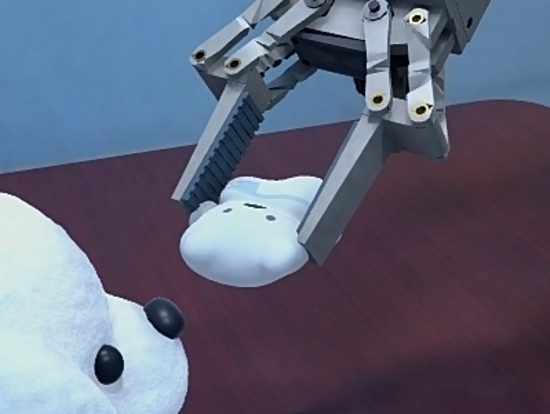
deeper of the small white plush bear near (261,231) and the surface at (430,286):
the surface at (430,286)
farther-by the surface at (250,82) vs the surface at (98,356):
14.8 centimetres
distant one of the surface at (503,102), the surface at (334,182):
the surface at (503,102)
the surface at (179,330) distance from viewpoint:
30.1 centimetres
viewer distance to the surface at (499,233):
67.1 centimetres
